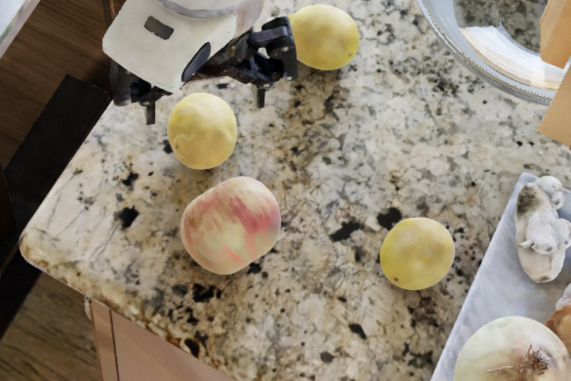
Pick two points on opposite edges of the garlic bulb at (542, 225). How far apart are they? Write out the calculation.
Real size ≈ 8.6 cm
Edges: (539, 177), (546, 281)
Size in the image = sqrt((546 - 539)^2 + (281 - 177)^2) = 104 px
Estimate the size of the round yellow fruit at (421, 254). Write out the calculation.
Real size ≈ 6.2 cm
Edges: (379, 254), (454, 254)
Size in the image = 454 - 379 = 75 px
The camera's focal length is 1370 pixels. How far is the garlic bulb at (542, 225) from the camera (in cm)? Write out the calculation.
Distance from the camera = focal length * real size / size in the image = 1370 * 8.6 / 104 = 113.3 cm
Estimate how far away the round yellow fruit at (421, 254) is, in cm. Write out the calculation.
Distance from the camera = focal length * real size / size in the image = 1370 * 6.2 / 75 = 113.3 cm
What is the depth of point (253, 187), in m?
1.117
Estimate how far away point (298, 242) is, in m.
1.176
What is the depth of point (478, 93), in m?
1.249
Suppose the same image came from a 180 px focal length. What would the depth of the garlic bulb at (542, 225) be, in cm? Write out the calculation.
Distance from the camera = focal length * real size / size in the image = 180 * 8.6 / 104 = 14.9 cm
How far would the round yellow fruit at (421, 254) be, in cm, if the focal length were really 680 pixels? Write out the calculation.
Distance from the camera = focal length * real size / size in the image = 680 * 6.2 / 75 = 56.2 cm
